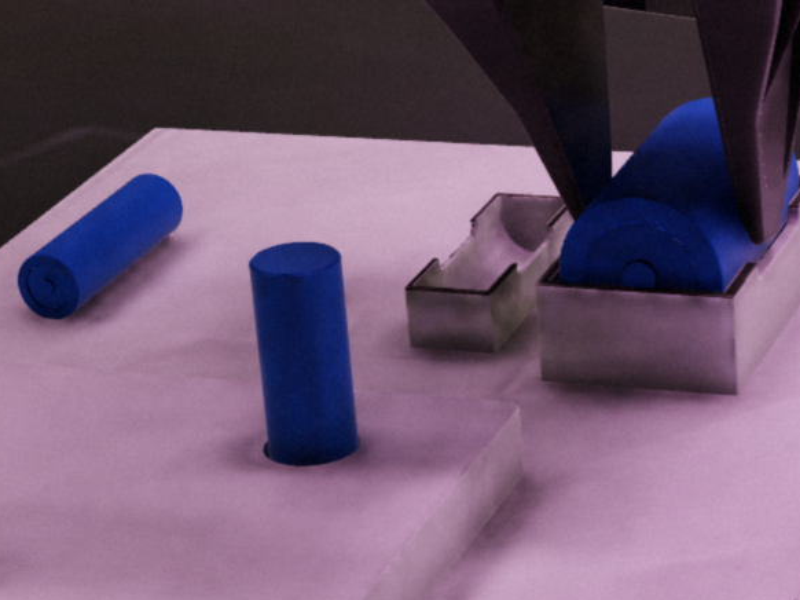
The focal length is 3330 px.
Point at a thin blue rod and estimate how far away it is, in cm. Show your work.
Pixel: (101, 245)
Opposite edges: (80, 218), (121, 273)
Apparent span = sqrt((121 - 80)^2 + (273 - 218)^2) = 69 px
Actual span: about 1.4 cm
Depth = focal length * actual span / apparent span = 3330 * 1.4 / 69 = 67.6 cm
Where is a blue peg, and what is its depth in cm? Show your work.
Pixel: (300, 315)
Opposite edges: (293, 242), (315, 465)
Apparent span = sqrt((315 - 293)^2 + (465 - 242)^2) = 224 px
Actual span: about 3.9 cm
Depth = focal length * actual span / apparent span = 3330 * 3.9 / 224 = 58.0 cm
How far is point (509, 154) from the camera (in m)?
0.762
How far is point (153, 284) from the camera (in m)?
0.702
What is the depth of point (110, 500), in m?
0.572
